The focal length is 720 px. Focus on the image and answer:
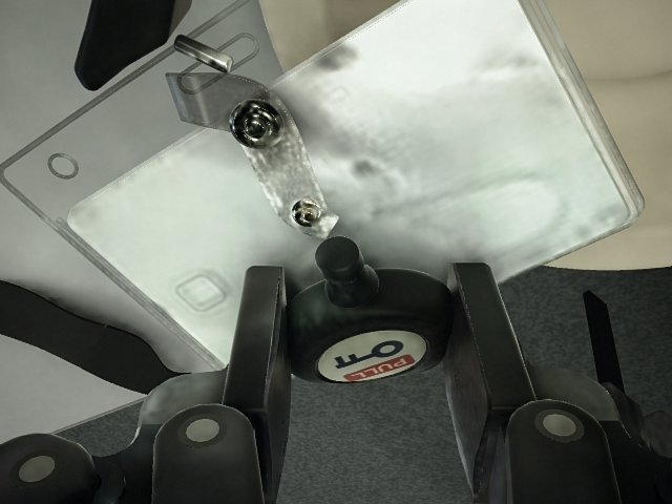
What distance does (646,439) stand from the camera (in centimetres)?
39.2

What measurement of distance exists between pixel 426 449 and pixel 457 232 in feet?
5.126

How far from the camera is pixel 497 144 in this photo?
0.114 meters

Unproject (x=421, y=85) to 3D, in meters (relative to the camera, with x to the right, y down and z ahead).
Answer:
(0.013, -0.025, 0.108)

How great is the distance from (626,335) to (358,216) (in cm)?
128.3

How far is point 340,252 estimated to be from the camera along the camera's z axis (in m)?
0.105

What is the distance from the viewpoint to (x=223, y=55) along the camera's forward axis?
0.093 metres

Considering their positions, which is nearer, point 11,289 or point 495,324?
point 495,324

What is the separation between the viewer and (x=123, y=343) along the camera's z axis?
27.5 centimetres

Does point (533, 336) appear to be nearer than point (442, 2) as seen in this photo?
No

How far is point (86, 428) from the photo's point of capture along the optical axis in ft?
5.741

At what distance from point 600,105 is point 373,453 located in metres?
1.547

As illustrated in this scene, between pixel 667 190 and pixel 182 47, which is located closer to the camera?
pixel 182 47

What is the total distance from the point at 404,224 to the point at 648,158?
0.086 metres

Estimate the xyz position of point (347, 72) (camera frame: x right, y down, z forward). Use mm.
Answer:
(2, -26, 107)

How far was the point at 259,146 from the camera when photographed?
0.108 m

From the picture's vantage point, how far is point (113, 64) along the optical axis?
0.343 ft
